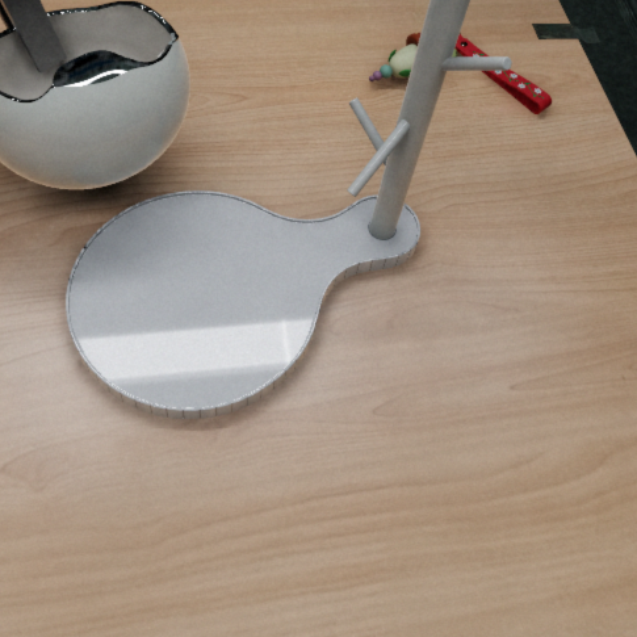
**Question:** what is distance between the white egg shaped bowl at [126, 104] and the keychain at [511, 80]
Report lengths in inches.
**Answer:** 14.0 inches.

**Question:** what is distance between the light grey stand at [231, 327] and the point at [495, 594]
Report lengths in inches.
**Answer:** 9.1 inches.

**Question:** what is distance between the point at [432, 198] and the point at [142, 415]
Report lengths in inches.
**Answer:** 10.7 inches.

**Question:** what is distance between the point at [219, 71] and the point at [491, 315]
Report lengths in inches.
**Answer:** 12.0 inches.

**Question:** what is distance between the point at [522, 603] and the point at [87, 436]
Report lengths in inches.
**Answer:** 11.0 inches.

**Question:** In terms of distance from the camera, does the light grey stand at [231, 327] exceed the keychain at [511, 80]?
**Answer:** Nope.

